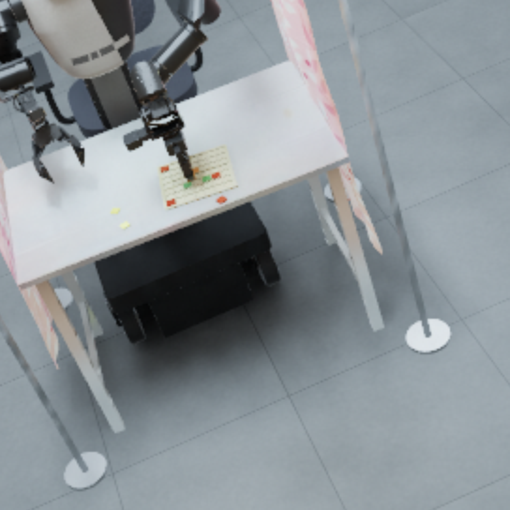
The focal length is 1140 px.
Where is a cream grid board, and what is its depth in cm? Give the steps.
Pixel: (199, 160)
Opposite edges: (161, 188), (232, 165)
Span in pixels = √((232 - 161)² + (188 - 165)²) = 75 px
Real span ≈ 21.8 cm
Depth = focal length · real span / span in pixels = 1140 · 21.8 / 75 = 331.4 cm
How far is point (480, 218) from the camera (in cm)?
395.4
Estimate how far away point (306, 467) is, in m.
3.36
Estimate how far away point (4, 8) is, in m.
3.26
